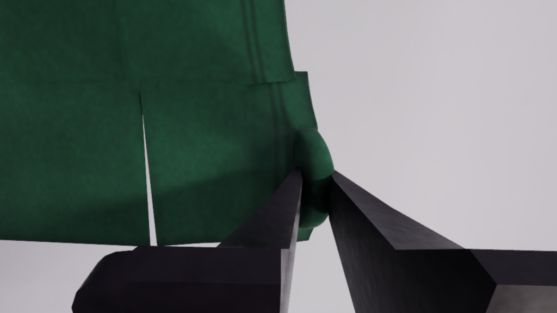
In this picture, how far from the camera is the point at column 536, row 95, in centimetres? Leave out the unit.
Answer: 43.1
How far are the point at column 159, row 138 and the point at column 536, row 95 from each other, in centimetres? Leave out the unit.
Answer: 56.0
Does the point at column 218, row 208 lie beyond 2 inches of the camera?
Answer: yes
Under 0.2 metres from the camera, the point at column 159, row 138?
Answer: yes
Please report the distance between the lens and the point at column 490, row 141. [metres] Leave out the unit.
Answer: 0.444
